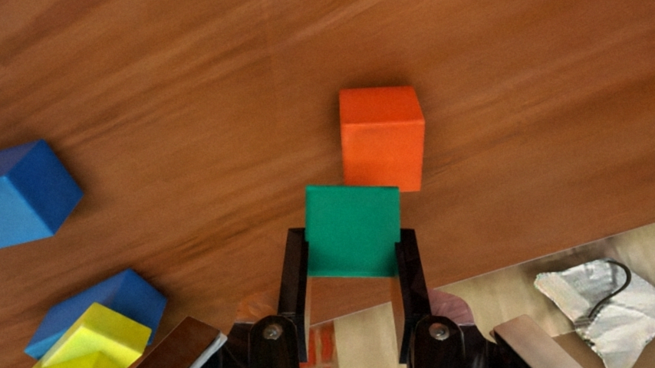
1. Should the end effector go left or right so it's aligned with the blue cube at (4,180)?
1. left
2. right
1
2. Is the long yellow block at (123,340) left or right of the gripper, and by how much?
1. 10 cm right
2. 10 cm left
2
3. How far does the cube at (386,160) sit from the gripper fingertips?
1. 1 cm
2. 6 cm
3. 3 cm
4. 2 cm
3
4. What lateral offset separates the crumpled silvery scrap at (620,333) from the gripper's fingertips?
1. 13 cm right
2. 13 cm left
1
